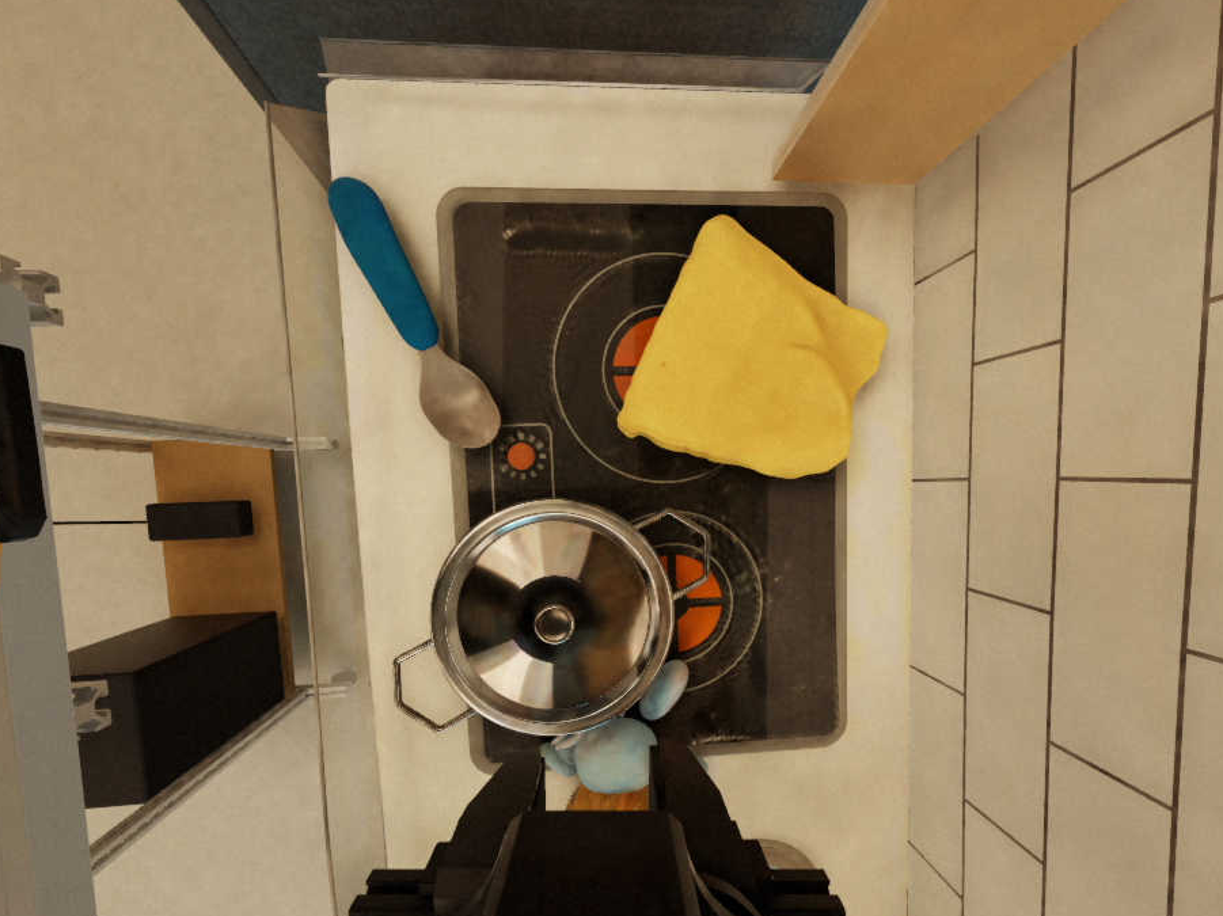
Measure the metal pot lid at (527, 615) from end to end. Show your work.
Physical size ≈ 8.3 cm
Opposite edges: (456, 615), (650, 615)
Size in pixels = 650 - 456 = 194 px
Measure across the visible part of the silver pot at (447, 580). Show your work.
Physical size ≈ 10.2 cm
Opposite edges: (443, 563), (658, 675)
Size in pixels = √((658 - 443)² + (675 - 563)²) = 242 px
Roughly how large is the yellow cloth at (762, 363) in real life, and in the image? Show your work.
Physical size ≈ 9.4 cm
Opposite edges: (658, 317), (852, 403)
Size in pixels = √((852 - 658)² + (403 - 317)²) = 212 px
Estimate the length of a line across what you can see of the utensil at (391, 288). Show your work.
Physical size ≈ 13.1 cm
Opposite edges: (331, 182), (481, 446)
Size in pixels = √((481 - 331)² + (446 - 182)²) = 304 px
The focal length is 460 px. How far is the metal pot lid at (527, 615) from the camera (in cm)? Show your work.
Depth = focal length × physical size / size in pixels = 460 × 8.3 / 194 = 19.7 cm
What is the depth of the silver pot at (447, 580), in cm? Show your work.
Depth = focal length × physical size / size in pixels = 460 × 10.2 / 242 = 19.4 cm
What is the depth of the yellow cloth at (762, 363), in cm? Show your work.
Depth = focal length × physical size / size in pixels = 460 × 9.4 / 212 = 20.4 cm
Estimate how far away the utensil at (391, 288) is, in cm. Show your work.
Depth = focal length × physical size / size in pixels = 460 × 13.1 / 304 = 19.8 cm
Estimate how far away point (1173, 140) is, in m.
0.132
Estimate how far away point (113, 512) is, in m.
0.842
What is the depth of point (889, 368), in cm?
23.5
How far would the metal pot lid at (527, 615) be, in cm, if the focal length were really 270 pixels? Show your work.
Depth = focal length × physical size / size in pixels = 270 × 8.3 / 194 = 11.6 cm
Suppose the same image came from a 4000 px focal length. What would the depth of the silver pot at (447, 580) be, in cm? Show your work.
Depth = focal length × physical size / size in pixels = 4000 × 10.2 / 242 = 168.6 cm
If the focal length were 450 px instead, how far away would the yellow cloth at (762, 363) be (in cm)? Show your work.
Depth = focal length × physical size / size in pixels = 450 × 9.4 / 212 = 20.0 cm
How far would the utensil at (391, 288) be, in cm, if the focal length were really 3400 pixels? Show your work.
Depth = focal length × physical size / size in pixels = 3400 × 13.1 / 304 = 146.5 cm
